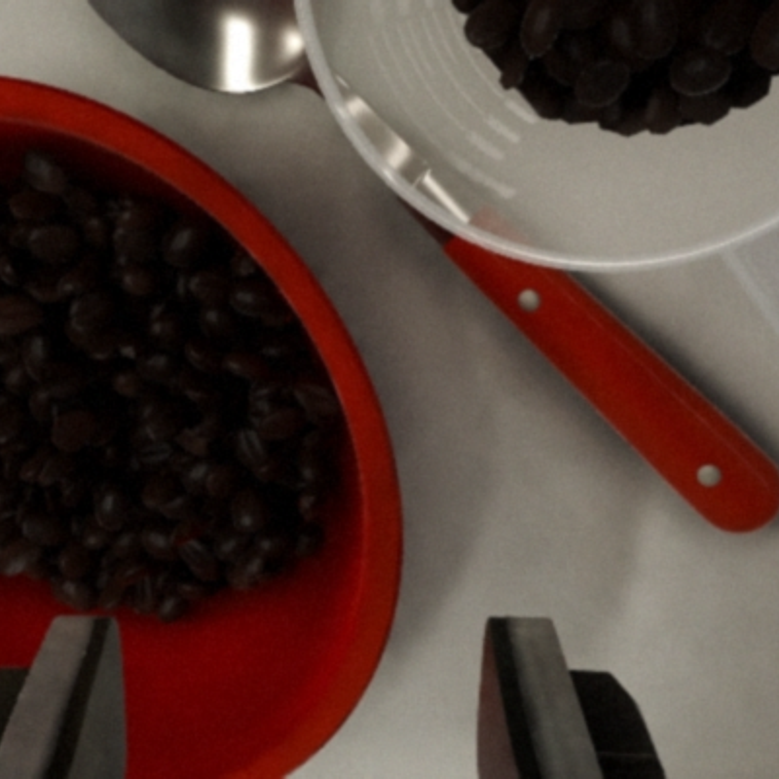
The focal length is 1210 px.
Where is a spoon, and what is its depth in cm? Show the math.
Pixel: (517, 287)
Edge pixels: (564, 378), (622, 321)
Apparent size = √((622 - 564)² + (378 - 321)²) = 81 px
Actual size ≈ 1.6 cm
Distance = focal length · actual size / apparent size = 1210 · 1.6 / 81 = 23.9 cm
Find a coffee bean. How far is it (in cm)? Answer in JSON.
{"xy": [776, 49], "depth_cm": 19.0}
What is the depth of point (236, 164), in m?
0.27
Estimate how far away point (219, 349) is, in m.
0.26
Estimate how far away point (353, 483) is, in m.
0.26
